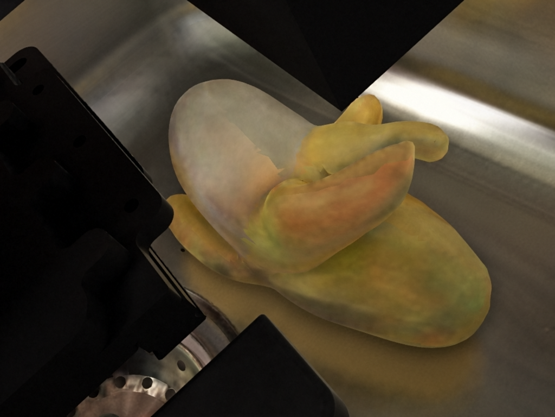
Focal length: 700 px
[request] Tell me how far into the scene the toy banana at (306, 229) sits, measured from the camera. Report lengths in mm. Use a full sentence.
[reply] The toy banana at (306, 229) has a depth from the camera of 202 mm.
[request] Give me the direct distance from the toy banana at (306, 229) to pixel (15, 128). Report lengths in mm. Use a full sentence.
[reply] The real-world distance between the toy banana at (306, 229) and pixel (15, 128) is approximately 101 mm.
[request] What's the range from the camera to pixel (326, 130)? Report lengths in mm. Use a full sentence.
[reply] The camera sees pixel (326, 130) at a depth of 232 mm.
